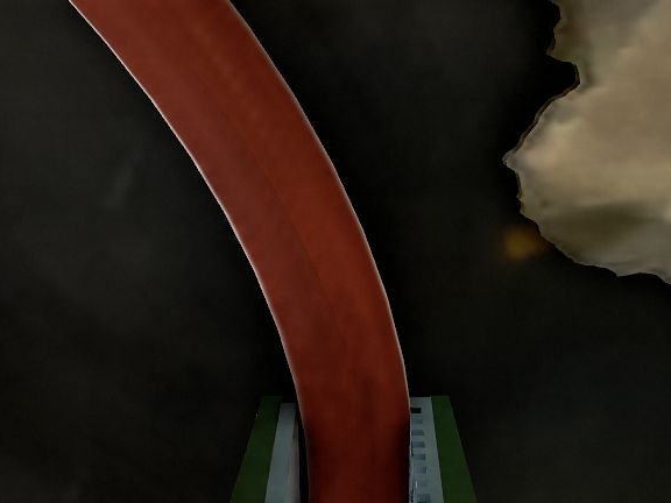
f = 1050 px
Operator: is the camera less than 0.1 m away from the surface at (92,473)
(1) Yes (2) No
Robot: 2
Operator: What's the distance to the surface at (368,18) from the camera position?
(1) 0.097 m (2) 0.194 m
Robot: 2
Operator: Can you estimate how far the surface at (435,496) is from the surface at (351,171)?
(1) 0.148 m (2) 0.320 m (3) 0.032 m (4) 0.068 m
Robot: 4
